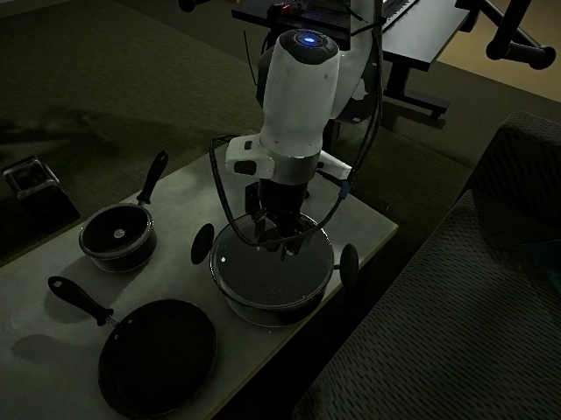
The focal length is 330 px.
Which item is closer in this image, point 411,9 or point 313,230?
point 313,230

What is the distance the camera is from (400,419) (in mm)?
595

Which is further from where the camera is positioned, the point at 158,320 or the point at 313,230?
the point at 158,320

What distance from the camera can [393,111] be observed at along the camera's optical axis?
1.954 meters

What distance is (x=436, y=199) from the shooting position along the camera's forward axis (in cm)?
149.5

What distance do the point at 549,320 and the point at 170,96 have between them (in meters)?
2.059

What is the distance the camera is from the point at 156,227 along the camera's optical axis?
2.695ft

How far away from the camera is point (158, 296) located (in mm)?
701

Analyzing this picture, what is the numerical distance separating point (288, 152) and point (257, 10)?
2.459ft

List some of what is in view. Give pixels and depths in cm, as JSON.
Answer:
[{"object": "black frying pan", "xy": [144, 369], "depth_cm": 60.4}, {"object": "small black saucepan", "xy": [149, 247], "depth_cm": 73.6}]

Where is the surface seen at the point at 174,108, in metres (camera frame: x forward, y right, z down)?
(1.966, -0.622, -0.597)

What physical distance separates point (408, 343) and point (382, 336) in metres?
0.053

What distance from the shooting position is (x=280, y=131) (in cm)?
41.5

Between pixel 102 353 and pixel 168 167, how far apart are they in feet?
3.818

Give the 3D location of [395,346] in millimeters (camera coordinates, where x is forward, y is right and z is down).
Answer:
(679, 235, 278)

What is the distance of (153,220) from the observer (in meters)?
0.836

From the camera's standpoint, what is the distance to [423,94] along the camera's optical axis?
188.7 centimetres

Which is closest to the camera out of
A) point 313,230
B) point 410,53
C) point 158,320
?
point 313,230
